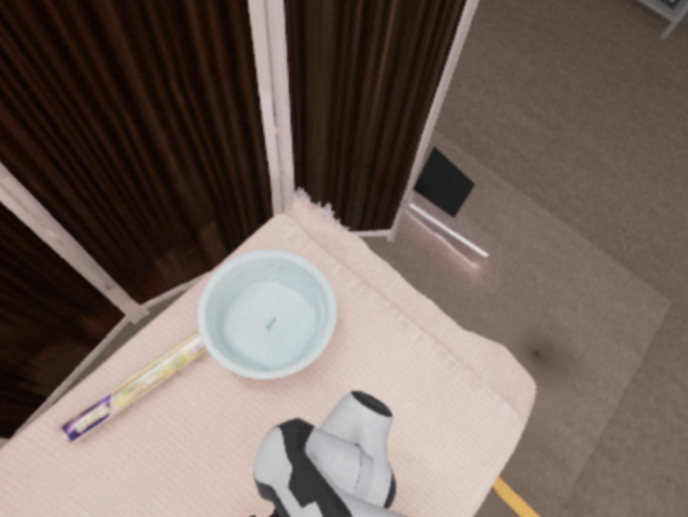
Is the long cling wrap roll seen at 85,424 located more distant from the camera compared to pixel 337,514? True or false?
=> true
Is the light blue basin seen at 242,322 located more distant from the camera compared to pixel 383,492? True or false?
=> true
Is pixel 279,487 located more distant from the camera compared to pixel 160,363? True or false?
=> false
